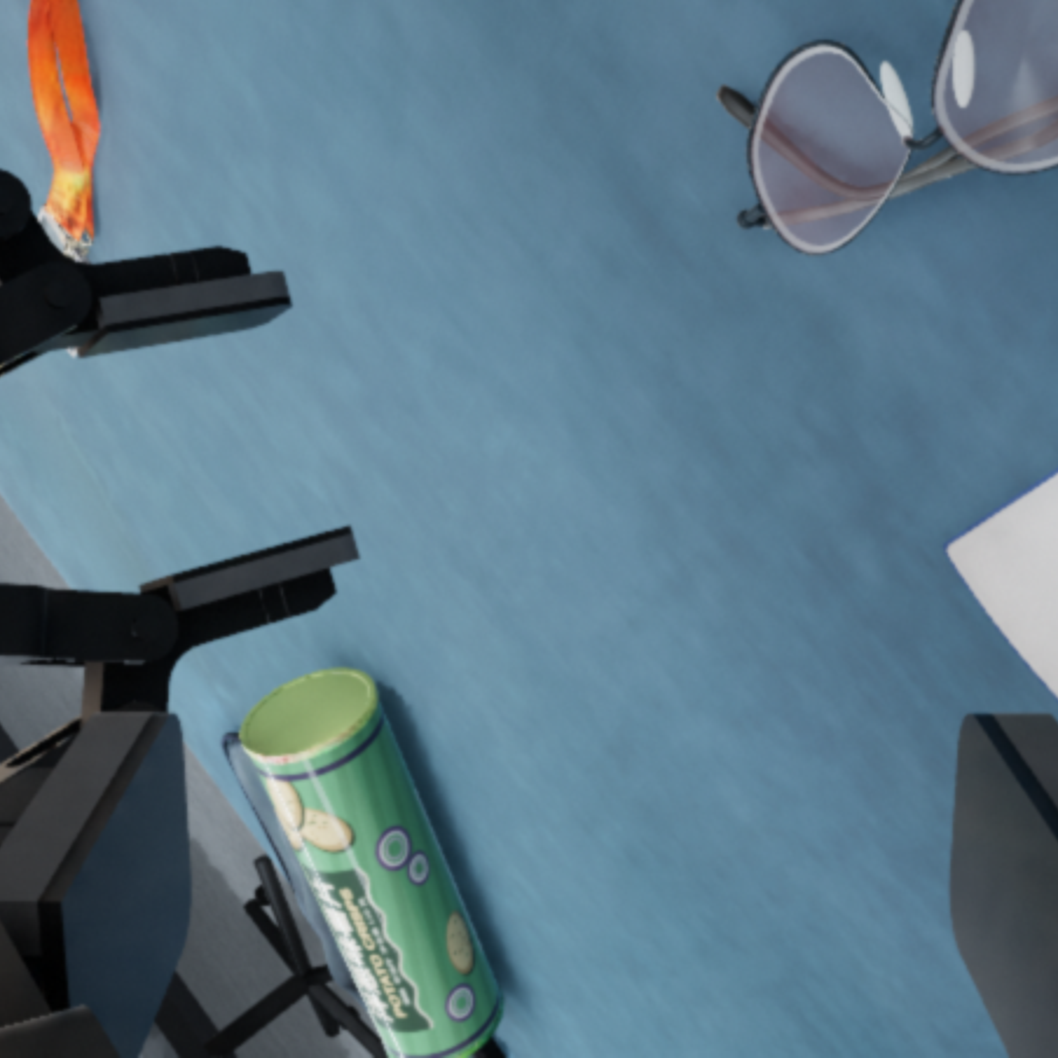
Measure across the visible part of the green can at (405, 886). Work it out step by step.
Actual span: about 6.4 cm
Endpoints: (327, 922), (449, 867)
Apparent span = sqrt((449 - 327)^2 + (922 - 867)^2) = 134 px
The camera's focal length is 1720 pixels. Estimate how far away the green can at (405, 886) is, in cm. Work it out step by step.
Depth = focal length * actual span / apparent span = 1720 * 6.4 / 134 = 82.1 cm
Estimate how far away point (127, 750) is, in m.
0.139
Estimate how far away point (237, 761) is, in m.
1.019
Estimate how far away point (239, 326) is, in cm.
33.7
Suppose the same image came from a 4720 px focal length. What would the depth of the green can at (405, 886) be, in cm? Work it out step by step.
Depth = focal length * actual span / apparent span = 4720 * 6.4 / 134 = 225.4 cm
